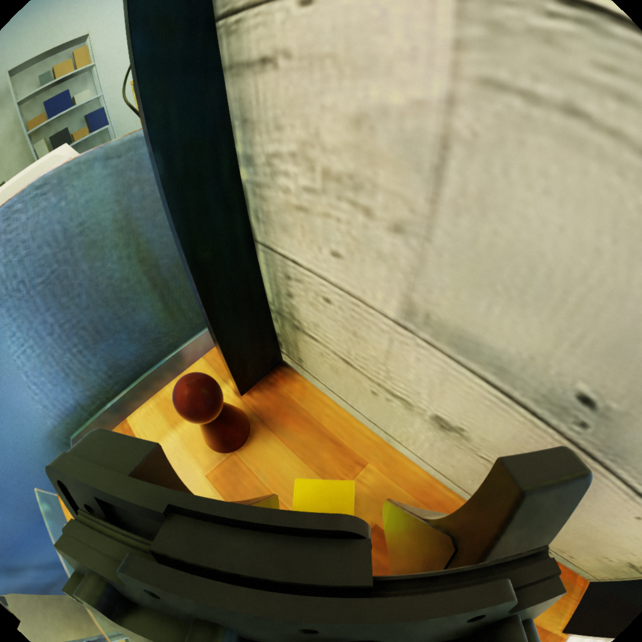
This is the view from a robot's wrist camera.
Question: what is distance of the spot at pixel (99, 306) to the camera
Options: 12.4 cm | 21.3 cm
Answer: 21.3 cm

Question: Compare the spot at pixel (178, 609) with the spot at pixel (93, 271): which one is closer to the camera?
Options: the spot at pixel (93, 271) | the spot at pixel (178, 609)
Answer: the spot at pixel (178, 609)

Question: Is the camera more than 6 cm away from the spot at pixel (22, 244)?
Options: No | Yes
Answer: Yes

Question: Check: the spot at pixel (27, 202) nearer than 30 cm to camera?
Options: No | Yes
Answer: Yes

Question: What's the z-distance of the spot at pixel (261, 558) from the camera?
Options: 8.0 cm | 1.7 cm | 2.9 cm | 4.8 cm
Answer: 2.9 cm

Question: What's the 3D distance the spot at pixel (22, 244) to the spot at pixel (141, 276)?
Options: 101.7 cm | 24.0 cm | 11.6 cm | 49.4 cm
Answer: 11.6 cm

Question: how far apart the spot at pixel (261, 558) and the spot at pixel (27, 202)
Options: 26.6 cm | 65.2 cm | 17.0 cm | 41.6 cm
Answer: 26.6 cm

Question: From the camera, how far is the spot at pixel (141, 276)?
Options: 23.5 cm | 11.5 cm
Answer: 23.5 cm

